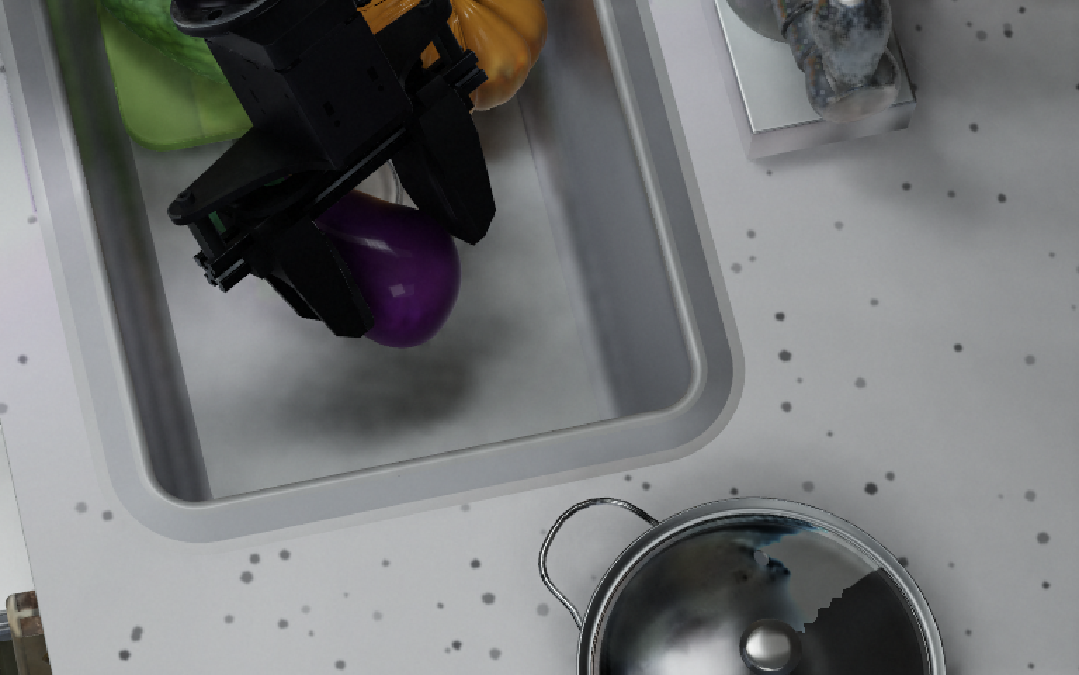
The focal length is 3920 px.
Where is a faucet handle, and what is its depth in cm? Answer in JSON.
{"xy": [859, 86], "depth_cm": 109.2}
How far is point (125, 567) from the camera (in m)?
1.078
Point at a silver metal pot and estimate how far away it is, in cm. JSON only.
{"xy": [583, 660], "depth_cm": 104.0}
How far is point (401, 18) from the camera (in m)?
1.117
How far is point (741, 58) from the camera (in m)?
1.131
